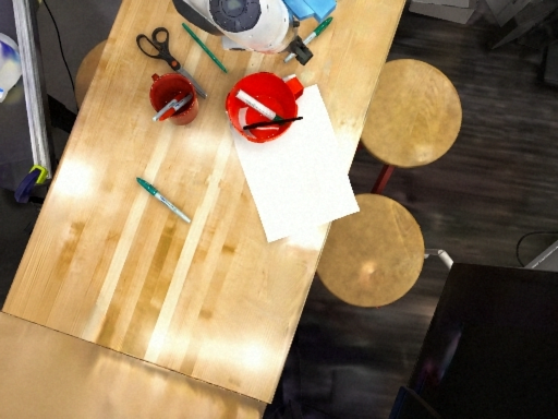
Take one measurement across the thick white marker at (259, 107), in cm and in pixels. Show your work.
Actual span ≈ 9.5 cm
Endpoints: (236, 92), (274, 117)
Span in the image = √((274 - 236)² + (117 - 92)²) = 45 px
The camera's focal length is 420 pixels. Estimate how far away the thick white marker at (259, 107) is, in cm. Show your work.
Depth = focal length · actual span / span in the image = 420 · 9.5 / 45 = 88.7 cm
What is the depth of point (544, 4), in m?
1.756
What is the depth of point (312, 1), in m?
0.691
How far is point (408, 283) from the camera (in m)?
1.224
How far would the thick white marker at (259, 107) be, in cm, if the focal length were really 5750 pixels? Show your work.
Depth = focal length · actual span / span in the image = 5750 · 9.5 / 45 = 1213.9 cm
